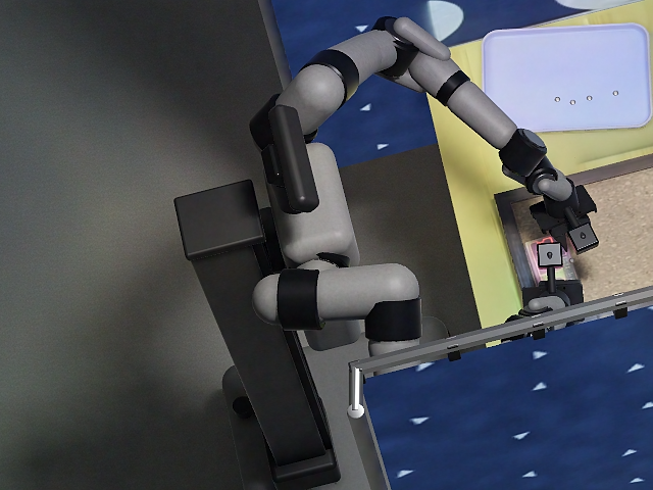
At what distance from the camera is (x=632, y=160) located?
3.785 metres

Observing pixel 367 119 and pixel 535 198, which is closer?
pixel 535 198

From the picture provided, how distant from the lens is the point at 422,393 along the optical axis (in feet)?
9.016

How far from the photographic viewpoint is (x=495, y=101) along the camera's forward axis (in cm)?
388.5

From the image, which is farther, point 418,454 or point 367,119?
point 367,119

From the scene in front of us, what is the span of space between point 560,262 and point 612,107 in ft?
1.440

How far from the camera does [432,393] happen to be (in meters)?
2.755

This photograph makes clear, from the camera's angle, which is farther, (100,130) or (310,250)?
(100,130)

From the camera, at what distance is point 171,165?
15.650ft

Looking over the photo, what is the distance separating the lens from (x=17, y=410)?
14.928ft

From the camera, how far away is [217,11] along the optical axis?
493.7cm

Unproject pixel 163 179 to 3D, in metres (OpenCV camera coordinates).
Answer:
(-0.366, -0.148, 4.758)

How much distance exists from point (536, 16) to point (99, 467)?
53.36 inches

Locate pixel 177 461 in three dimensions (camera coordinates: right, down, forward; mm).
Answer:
(-314, 456, 4452)

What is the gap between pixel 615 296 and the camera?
8.605ft

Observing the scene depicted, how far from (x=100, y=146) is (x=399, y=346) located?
1.749m

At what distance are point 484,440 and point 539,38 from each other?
1.201 m
